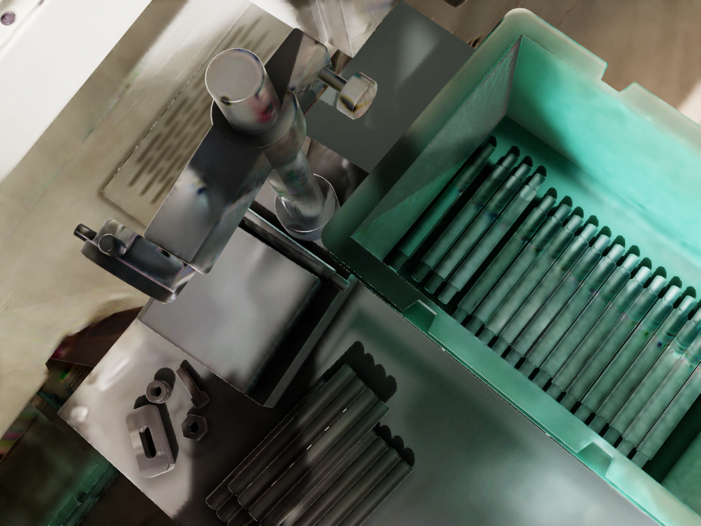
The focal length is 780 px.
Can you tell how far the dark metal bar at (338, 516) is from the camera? Around 0.587 metres
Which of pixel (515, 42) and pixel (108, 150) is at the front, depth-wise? Pixel (515, 42)
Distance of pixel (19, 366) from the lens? Around 1.034 metres
